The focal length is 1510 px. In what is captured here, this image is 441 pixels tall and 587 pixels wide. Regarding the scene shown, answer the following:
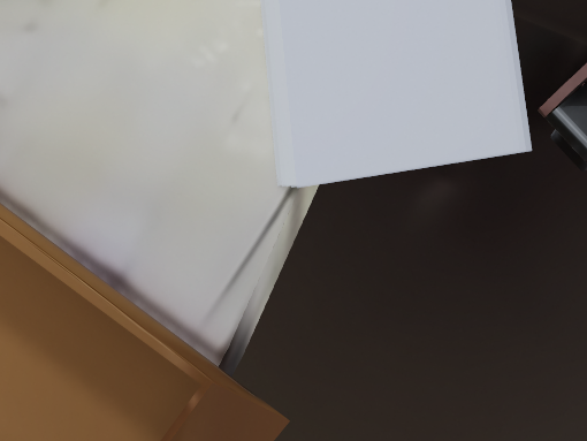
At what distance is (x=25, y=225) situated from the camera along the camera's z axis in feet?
2.391

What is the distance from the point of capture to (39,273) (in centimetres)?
71.9

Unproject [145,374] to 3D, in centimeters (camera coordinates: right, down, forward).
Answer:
(-6.8, 7.1, 69.4)

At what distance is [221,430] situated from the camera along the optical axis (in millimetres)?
651

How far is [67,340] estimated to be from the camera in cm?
70.7

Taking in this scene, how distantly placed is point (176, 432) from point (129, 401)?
6.9cm

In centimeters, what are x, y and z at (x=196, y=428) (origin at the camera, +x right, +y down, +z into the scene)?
(-4.1, 8.8, 63.9)

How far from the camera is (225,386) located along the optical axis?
0.646 metres

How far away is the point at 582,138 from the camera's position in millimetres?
573

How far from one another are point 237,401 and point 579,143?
185mm

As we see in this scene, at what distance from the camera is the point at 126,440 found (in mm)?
688

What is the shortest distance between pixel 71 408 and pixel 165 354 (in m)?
0.083

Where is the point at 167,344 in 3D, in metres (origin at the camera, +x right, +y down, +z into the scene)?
(-0.055, 0.054, 0.653)

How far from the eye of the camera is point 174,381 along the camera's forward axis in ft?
2.262

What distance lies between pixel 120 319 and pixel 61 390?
2.94 inches

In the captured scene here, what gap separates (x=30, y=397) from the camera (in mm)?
704
